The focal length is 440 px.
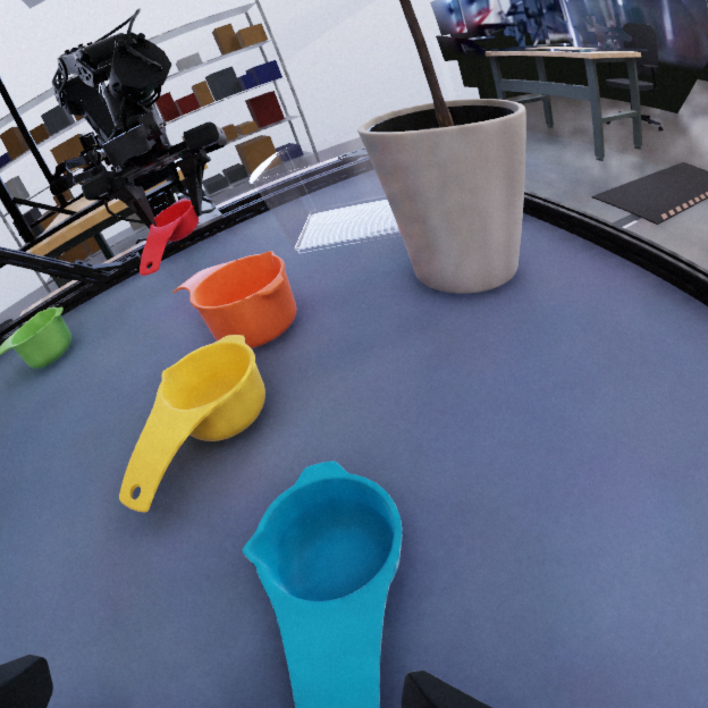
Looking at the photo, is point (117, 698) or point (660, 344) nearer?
point (117, 698)

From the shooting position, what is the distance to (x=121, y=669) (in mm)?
161

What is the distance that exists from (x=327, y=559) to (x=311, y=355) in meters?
0.170

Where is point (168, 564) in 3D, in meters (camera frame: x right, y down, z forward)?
(-0.102, 0.120, 0.212)

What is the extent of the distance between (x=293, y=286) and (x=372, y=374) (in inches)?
6.65

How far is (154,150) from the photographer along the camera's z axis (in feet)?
1.429

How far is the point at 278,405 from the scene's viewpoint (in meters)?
0.299

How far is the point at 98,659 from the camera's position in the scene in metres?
0.165

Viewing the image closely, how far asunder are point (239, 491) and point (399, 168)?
0.239 m

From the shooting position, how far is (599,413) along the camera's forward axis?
0.232 metres

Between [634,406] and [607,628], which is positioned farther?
[634,406]

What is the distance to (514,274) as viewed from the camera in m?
0.354

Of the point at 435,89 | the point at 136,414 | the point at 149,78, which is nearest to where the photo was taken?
the point at 435,89

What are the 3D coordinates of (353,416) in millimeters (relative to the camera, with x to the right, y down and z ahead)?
(0, 40, 275)

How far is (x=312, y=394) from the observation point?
0.300 meters

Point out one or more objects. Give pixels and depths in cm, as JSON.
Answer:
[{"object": "yellow measuring cup", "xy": [210, 411], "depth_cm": 25.0}, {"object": "green measuring cup", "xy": [48, 345], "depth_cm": 43.6}, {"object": "teal measuring cup", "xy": [348, 525], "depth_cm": 21.0}, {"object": "green plant", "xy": [464, 215], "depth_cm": 29.7}, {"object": "orange measuring cup", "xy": [238, 304], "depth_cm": 32.6}]

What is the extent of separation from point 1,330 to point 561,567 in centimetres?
82.5

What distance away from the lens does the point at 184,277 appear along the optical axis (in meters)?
0.532
